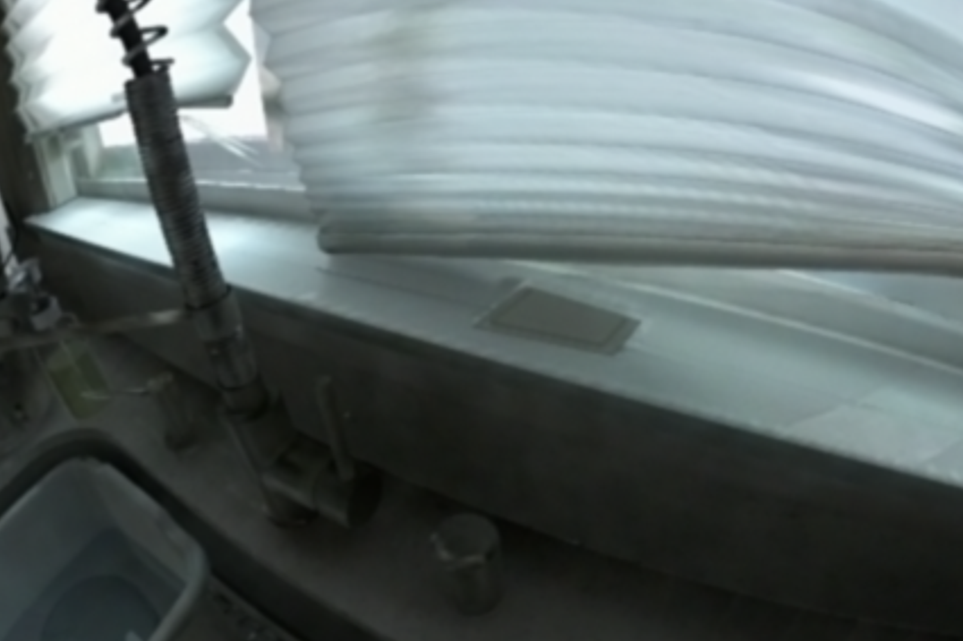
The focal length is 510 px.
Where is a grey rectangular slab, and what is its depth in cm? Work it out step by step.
Pixel: (551, 318)
Endpoints: (498, 306), (631, 334)
Apparent span = √((631 - 498)² + (334 - 306)²) = 136 px
Physical span ≈ 7.8 cm
Distance from the camera = focal length · physical span / apparent span = 510 · 7.8 / 136 = 29.2 cm
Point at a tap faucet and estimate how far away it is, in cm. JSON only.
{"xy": [302, 463], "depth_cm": 31.8}
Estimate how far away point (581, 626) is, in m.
0.297
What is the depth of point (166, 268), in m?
0.380
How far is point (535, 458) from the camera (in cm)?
32.2
